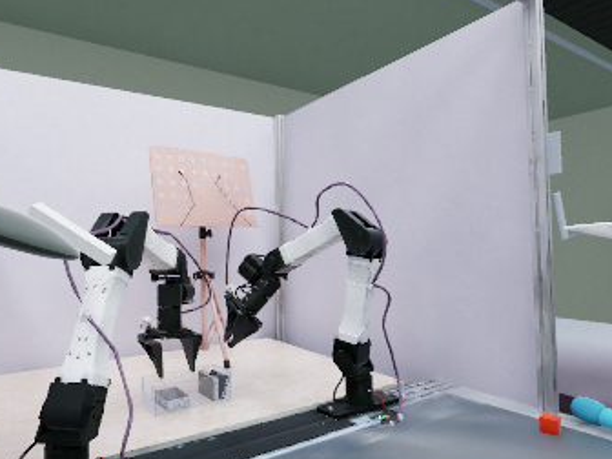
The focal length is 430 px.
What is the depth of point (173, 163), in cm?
138.5
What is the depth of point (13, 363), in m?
1.302
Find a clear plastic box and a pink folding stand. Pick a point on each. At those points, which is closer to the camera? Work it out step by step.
Clear plastic box: pixel (170, 397), depth ≈ 95.9 cm
Pink folding stand: pixel (214, 206), depth ≈ 145.8 cm
Depths: 95.9 < 145.8
Answer: clear plastic box
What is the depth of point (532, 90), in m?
0.952
